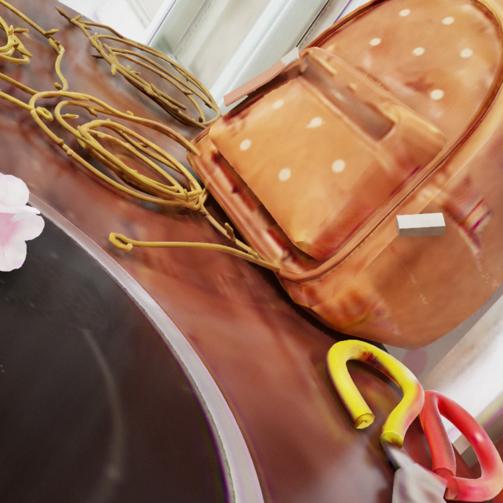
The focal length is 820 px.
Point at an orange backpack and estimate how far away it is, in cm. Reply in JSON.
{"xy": [364, 173], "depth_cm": 44.7}
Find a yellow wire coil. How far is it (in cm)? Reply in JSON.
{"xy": [133, 179], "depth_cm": 47.5}
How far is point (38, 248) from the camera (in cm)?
36.0
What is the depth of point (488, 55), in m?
0.452
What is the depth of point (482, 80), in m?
0.448
